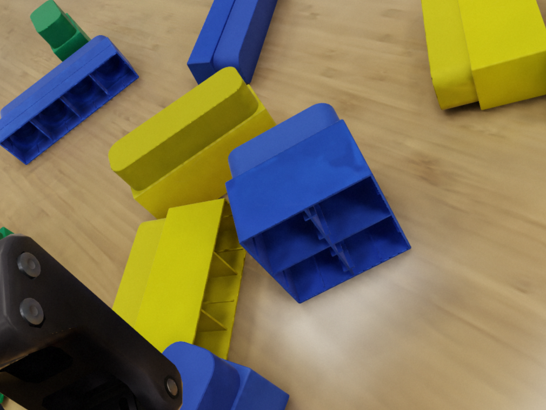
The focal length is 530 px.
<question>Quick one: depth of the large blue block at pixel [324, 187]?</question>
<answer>roughly 0.220 m</answer>
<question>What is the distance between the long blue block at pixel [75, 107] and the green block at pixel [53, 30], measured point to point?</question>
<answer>roughly 0.074 m</answer>
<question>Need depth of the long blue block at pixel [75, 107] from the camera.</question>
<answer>roughly 0.483 m</answer>
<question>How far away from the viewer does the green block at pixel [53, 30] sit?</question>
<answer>roughly 0.485 m</answer>
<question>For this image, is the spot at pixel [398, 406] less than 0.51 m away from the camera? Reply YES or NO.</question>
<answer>YES</answer>
